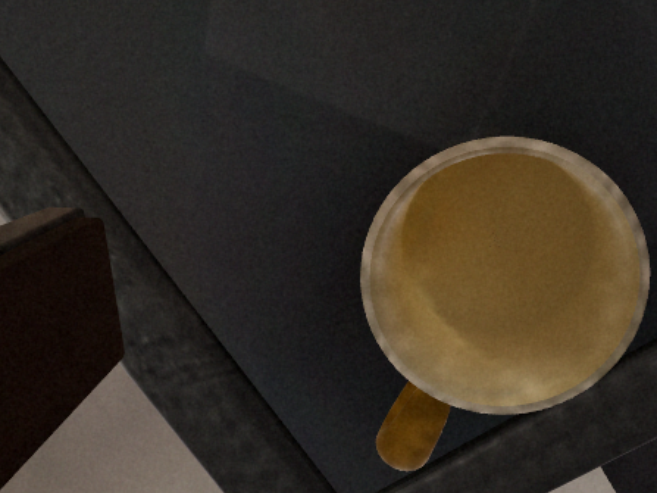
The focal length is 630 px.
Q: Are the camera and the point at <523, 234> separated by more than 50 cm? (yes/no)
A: no
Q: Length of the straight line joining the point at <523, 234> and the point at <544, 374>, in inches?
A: roughly 3 in
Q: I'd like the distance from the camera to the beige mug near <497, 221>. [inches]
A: roughly 10 in
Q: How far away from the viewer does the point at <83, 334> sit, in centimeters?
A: roughly 8 cm
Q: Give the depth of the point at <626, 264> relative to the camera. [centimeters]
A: roughly 19 cm
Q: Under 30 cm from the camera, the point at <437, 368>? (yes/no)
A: yes
